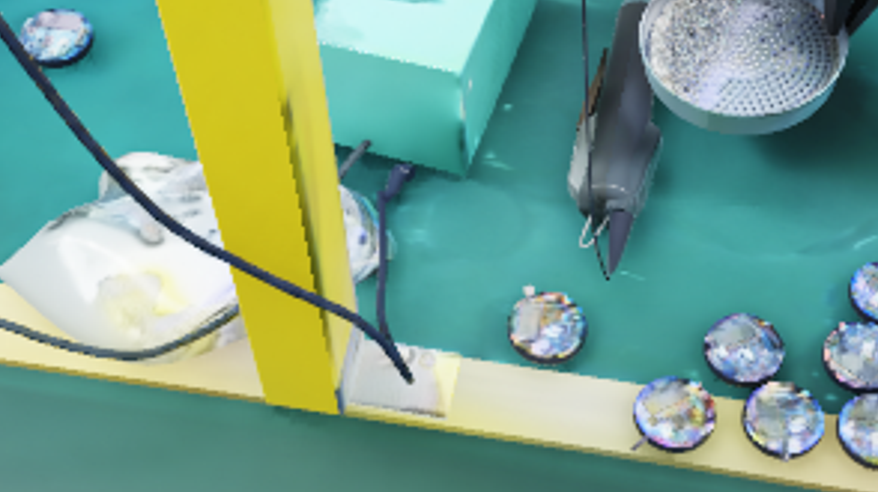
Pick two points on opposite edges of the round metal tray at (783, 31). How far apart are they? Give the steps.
Physical span ~ 12.0 cm
Opposite edges: (642, 47), (848, 47)
Span in the image = 848 - 642 = 206 px
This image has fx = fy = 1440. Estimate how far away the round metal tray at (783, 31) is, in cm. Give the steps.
Depth = focal length * physical span / span in the image = 1440 * 12.0 / 206 = 83.9 cm
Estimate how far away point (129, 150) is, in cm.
88.5
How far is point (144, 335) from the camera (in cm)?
79.2
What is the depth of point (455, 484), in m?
0.781
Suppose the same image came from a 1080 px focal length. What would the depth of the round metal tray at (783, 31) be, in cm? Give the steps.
Depth = focal length * physical span / span in the image = 1080 * 12.0 / 206 = 62.9 cm
